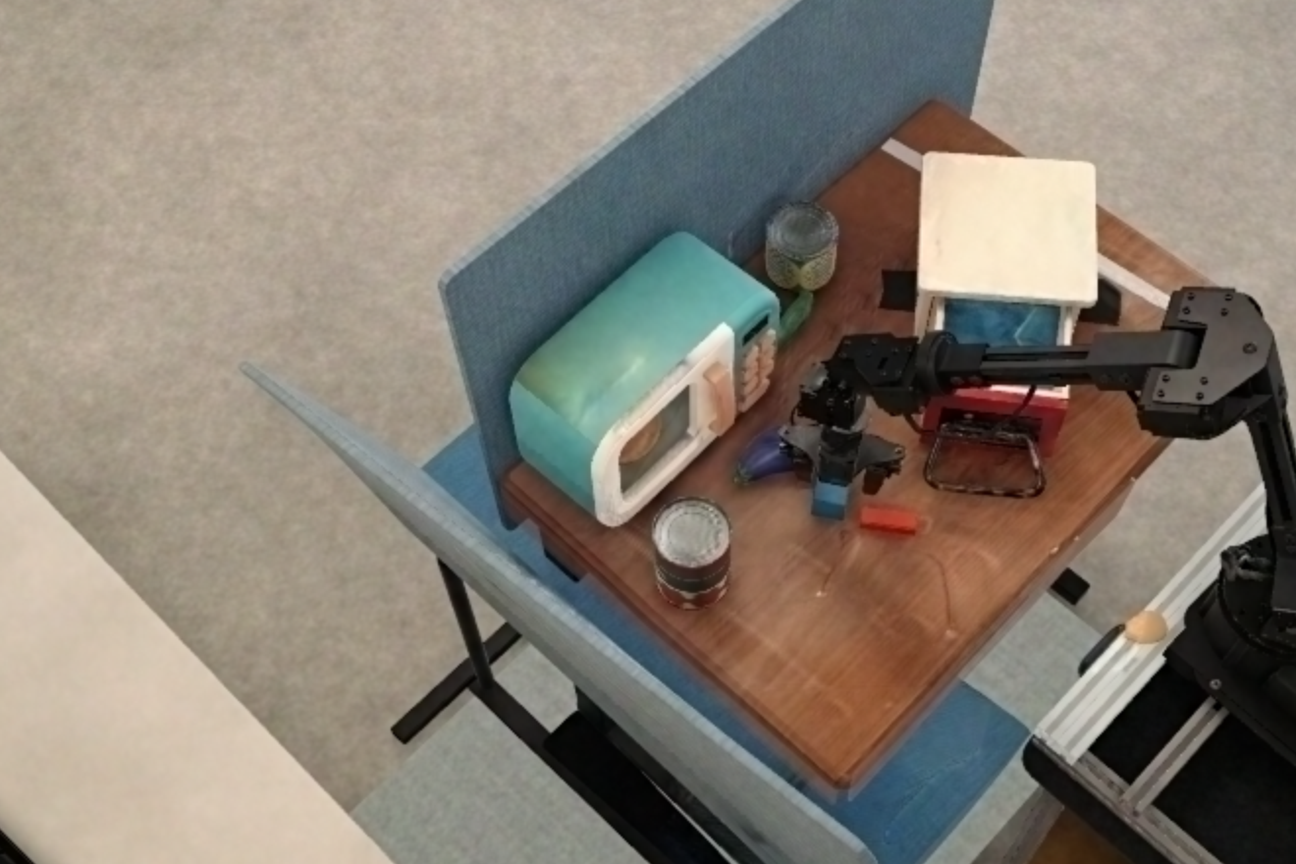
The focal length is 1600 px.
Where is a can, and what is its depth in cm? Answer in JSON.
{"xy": [788, 258], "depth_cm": 143.6}
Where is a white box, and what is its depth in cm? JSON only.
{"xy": [982, 216], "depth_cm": 138.9}
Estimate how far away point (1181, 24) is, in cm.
252.1
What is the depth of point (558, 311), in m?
1.293
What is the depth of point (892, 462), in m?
1.289
